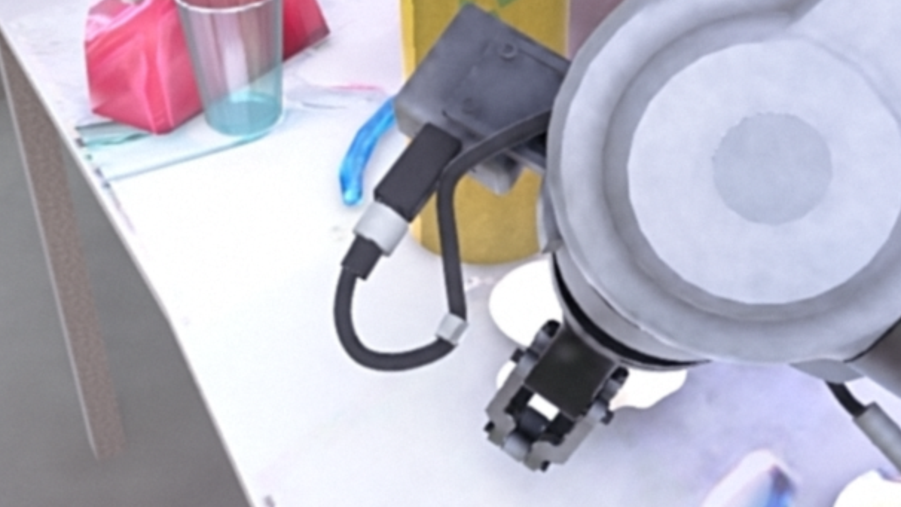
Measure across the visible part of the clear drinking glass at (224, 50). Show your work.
Actual size ≈ 6.3 cm
Opposite edges: (188, 50), (282, 50)
Size in pixels = 282 - 188 = 94 px
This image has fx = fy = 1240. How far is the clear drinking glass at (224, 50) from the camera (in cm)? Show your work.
Distance = focal length · actual size / size in pixels = 1240 · 6.3 / 94 = 83.1 cm
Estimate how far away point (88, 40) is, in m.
0.866
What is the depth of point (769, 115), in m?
0.240
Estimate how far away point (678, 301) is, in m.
0.268
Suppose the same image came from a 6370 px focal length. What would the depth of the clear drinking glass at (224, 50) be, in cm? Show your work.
Distance = focal length · actual size / size in pixels = 6370 · 6.3 / 94 = 426.9 cm
